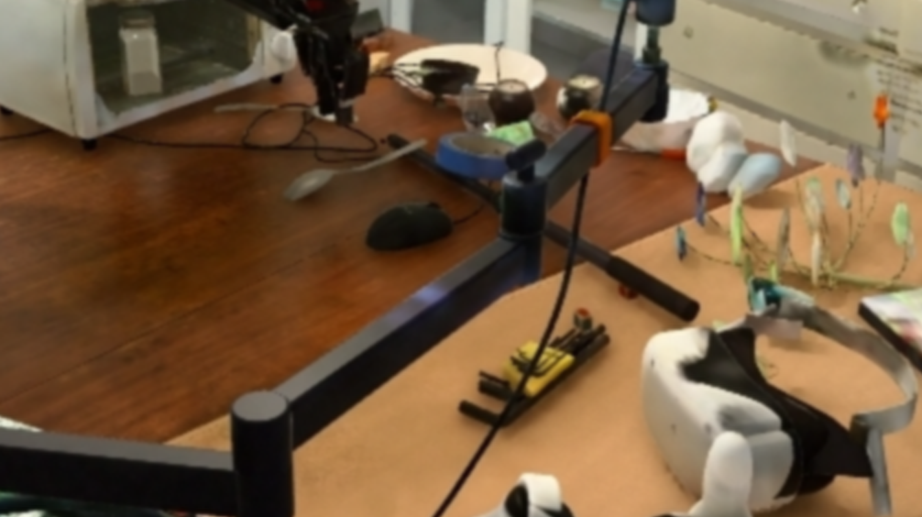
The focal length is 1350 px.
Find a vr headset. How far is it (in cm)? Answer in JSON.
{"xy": [685, 386], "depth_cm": 110.1}
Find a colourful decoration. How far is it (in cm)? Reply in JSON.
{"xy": [736, 234], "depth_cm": 146.3}
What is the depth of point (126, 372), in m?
1.247
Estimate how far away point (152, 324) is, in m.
1.326
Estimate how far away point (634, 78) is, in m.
0.889
